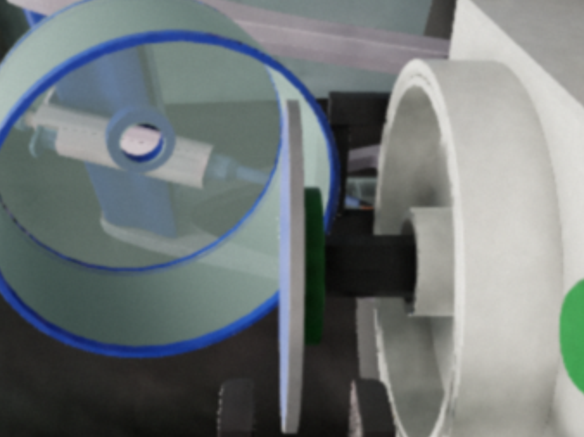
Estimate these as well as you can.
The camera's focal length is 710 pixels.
the wafer at x=292, y=244 camera depth (millimeters)	186
less depth (point x=339, y=256 vs point x=154, y=436)	point x=339, y=256
point x=413, y=123 depth estimate (millimeters)	275
point x=256, y=349 camera depth (millimeters)	943
z offset point x=344, y=26 from point x=457, y=30 (millimeters)	91
